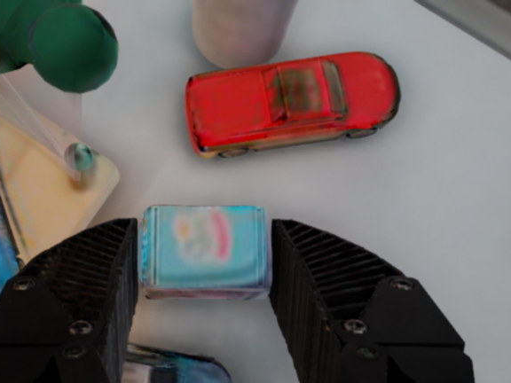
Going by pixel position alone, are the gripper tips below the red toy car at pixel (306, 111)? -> Yes.
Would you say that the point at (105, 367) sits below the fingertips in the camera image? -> Yes.
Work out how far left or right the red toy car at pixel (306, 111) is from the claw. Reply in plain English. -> From here, 0.034 metres right.
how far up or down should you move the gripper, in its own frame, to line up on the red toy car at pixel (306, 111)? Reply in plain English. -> Looks like 0.042 metres up.
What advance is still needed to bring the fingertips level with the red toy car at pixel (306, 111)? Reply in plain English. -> 0.020 metres from the fingertips.
